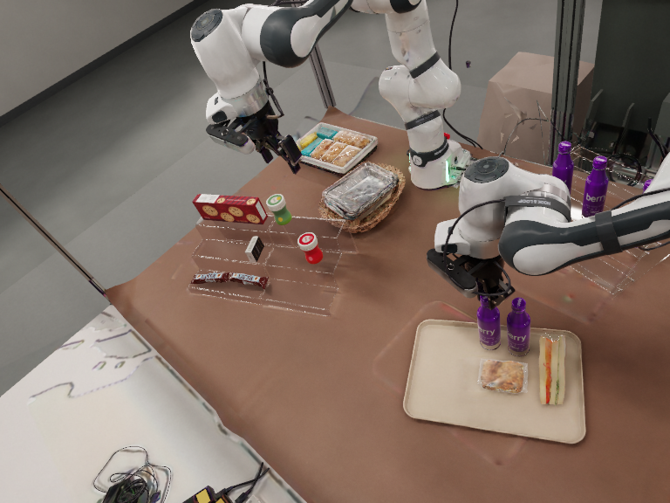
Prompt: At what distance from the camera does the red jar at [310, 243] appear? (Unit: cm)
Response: 132

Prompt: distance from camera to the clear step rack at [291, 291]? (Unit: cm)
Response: 142

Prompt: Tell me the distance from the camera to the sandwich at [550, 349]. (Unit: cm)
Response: 101

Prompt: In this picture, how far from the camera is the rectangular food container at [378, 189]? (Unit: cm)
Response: 158

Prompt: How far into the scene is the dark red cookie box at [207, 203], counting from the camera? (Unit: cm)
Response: 148

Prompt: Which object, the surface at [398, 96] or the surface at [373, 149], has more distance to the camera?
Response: surface at [373, 149]

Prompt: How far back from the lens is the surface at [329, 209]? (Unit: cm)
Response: 162

